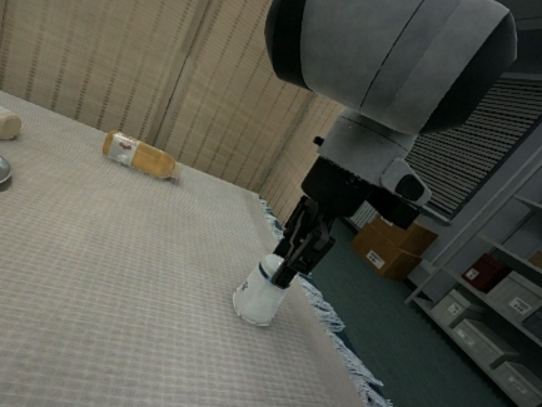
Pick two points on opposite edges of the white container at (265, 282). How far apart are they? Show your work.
Real span ≈ 10.0 cm
Edge pixels: (246, 320), (279, 256)
Span in the image = √((279 − 246)² + (320 − 256)²) = 72 px
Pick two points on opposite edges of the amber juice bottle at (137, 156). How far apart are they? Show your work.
Real span ≈ 6.2 cm
Edge pixels: (133, 167), (143, 142)
Span in the image = √((143 − 133)² + (167 − 142)²) = 27 px
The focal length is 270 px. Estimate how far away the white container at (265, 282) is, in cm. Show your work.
Distance from the camera = focal length × real span ÷ span in the image = 270 × 10.0 ÷ 72 = 37.5 cm
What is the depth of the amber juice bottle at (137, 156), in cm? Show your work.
Distance from the camera = focal length × real span ÷ span in the image = 270 × 6.2 ÷ 27 = 62.0 cm
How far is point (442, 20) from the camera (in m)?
0.17
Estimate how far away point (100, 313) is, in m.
0.28
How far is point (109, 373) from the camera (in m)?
0.24
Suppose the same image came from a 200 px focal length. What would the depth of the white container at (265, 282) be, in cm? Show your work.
Distance from the camera = focal length × real span ÷ span in the image = 200 × 10.0 ÷ 72 = 27.8 cm
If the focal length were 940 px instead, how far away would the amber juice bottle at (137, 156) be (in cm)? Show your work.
Distance from the camera = focal length × real span ÷ span in the image = 940 × 6.2 ÷ 27 = 215.9 cm
